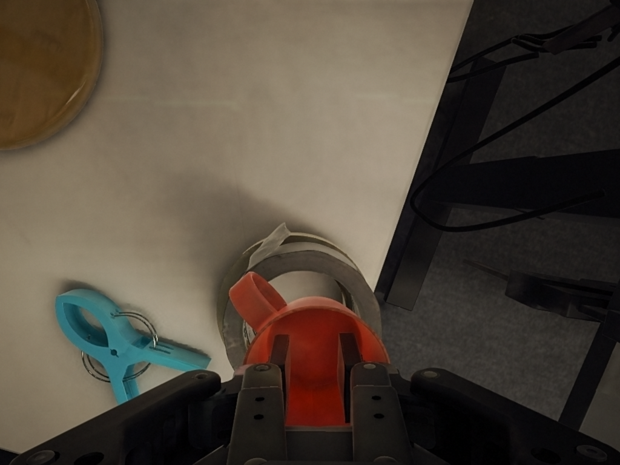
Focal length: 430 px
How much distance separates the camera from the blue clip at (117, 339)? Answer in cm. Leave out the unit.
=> 32.3
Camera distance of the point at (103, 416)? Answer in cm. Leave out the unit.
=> 11.0
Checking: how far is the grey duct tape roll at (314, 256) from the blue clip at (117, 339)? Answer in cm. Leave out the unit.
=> 17.0
